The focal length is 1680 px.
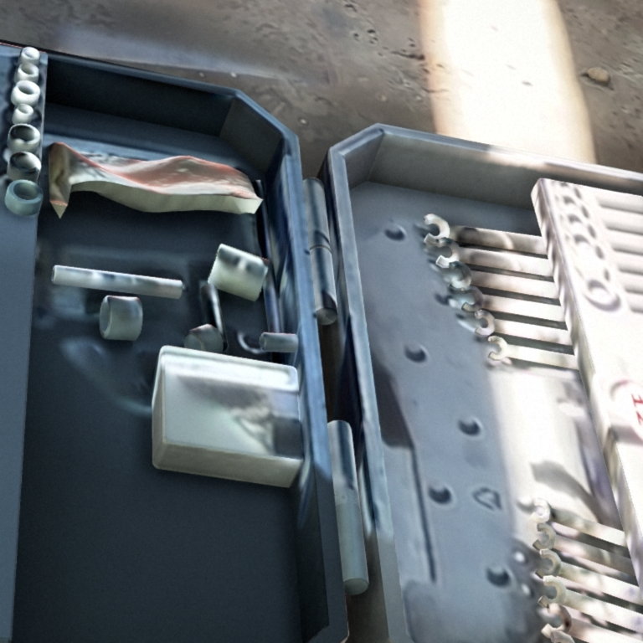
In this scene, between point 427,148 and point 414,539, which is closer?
point 414,539

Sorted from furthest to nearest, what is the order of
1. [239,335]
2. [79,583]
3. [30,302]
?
[239,335] → [30,302] → [79,583]

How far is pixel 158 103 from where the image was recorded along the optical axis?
1.066m

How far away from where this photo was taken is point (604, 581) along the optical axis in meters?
0.929

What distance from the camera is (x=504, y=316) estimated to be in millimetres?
1074

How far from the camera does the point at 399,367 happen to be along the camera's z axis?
1010 mm

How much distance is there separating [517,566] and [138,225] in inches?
11.83

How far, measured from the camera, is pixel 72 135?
1043mm

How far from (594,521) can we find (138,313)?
0.289 metres

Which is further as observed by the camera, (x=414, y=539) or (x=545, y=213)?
(x=545, y=213)

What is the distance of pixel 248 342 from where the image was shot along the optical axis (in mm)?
967

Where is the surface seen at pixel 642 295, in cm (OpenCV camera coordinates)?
(20.5, -1.6, 107.4)

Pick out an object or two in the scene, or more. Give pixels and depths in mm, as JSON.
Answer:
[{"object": "loose socket", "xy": [117, 319], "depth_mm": 918}]

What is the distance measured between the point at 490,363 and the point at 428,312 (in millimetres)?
51

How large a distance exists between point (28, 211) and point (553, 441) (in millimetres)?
339

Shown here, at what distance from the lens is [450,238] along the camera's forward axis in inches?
43.27

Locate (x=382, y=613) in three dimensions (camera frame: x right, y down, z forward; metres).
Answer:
(0.030, 0.144, 0.829)

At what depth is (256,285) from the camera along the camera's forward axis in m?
0.975
